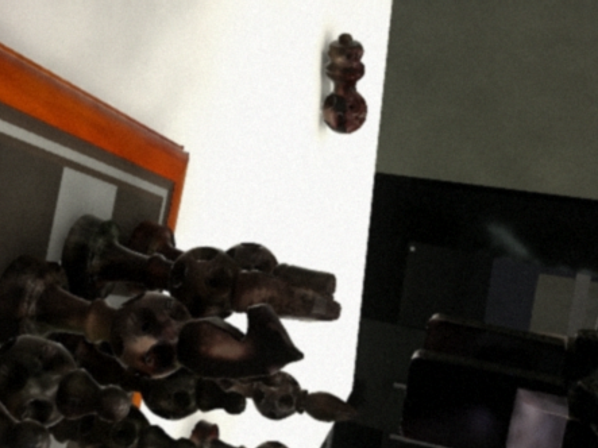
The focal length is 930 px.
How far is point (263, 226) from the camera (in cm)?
56.9
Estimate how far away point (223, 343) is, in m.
0.26
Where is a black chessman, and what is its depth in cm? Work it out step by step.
Position in the image: (165, 325)
Opposite edges: (138, 374), (155, 291)
Span in the image = sqrt((155 - 138)^2 + (374 - 291)^2) = 85 px
True span ≈ 2.5 cm
Distance from the camera = focal length * true span / span in the image = 930 * 2.5 / 85 = 27.4 cm
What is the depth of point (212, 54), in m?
0.44
